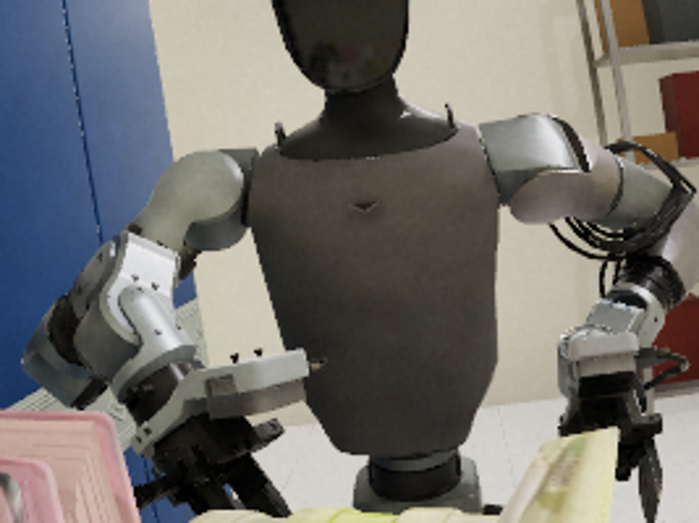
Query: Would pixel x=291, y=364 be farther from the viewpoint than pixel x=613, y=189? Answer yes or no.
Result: no
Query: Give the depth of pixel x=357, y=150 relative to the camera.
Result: 61.6 centimeters
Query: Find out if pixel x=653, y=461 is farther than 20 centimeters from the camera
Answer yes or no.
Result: yes
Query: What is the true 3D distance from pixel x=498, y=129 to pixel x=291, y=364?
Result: 30.9 centimeters
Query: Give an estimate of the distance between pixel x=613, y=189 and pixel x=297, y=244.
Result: 27.4 centimeters
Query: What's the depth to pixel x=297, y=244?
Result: 62.3 centimeters
